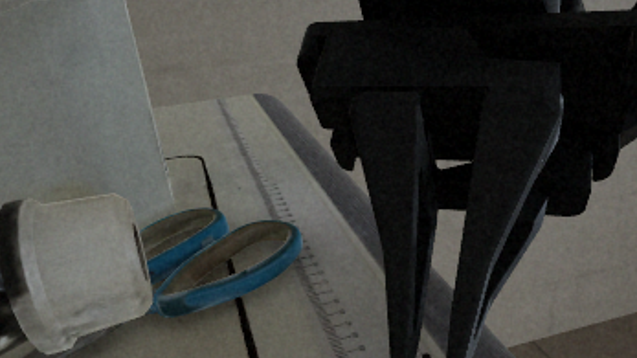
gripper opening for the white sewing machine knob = 1.7 centimetres.
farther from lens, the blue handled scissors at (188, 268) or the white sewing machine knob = The blue handled scissors.
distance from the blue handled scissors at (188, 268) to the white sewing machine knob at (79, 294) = 23.6 centimetres.
